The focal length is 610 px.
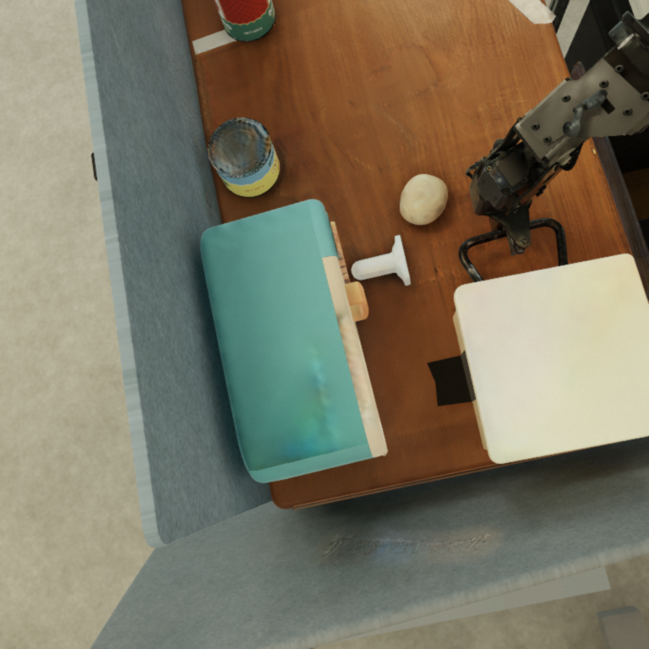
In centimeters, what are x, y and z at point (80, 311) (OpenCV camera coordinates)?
(-54.3, -2.9, 136.1)

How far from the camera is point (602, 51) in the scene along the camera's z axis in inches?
33.90

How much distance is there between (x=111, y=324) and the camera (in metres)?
1.35

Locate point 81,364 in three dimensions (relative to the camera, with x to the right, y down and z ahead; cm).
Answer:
(-53.1, 8.8, 133.6)

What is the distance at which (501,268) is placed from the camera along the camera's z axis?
23.93 inches

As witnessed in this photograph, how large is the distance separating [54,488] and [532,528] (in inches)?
43.49

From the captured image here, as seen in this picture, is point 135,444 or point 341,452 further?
point 341,452

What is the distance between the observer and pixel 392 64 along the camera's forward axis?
0.67m

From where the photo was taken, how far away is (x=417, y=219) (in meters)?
0.60

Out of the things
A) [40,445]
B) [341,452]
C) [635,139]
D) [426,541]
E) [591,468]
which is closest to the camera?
[341,452]

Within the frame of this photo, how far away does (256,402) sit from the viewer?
45.5 cm

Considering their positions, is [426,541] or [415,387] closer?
[426,541]

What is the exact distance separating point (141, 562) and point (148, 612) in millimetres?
773

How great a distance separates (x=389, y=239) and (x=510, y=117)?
0.18 meters

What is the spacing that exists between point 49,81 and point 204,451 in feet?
4.59

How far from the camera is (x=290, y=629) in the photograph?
0.44m

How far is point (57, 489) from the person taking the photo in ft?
4.22
